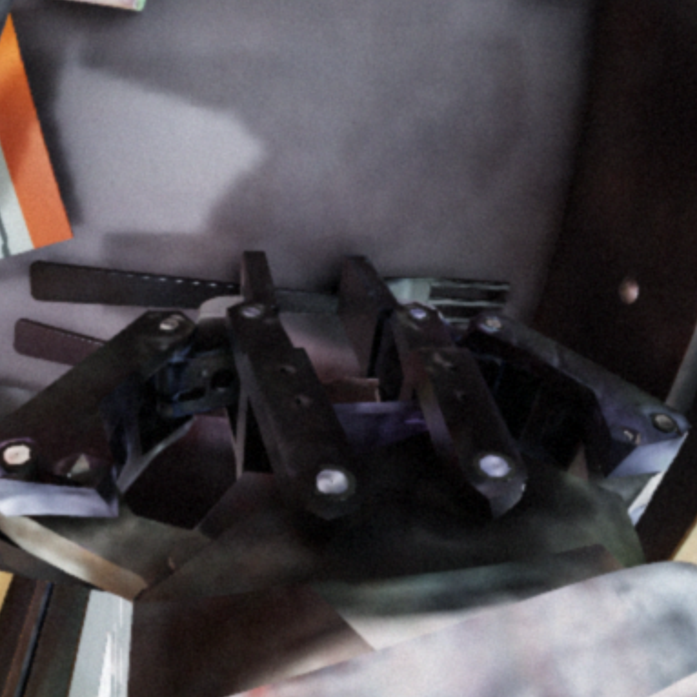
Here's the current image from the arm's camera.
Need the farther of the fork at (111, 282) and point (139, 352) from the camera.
fork at (111, 282)
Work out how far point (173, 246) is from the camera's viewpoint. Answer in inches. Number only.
6.3
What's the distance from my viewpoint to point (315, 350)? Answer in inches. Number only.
7.4
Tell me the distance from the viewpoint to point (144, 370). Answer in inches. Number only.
4.0
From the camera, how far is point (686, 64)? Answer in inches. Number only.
4.8
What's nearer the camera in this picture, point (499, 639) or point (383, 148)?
point (499, 639)
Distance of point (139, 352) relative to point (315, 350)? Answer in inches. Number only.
3.6
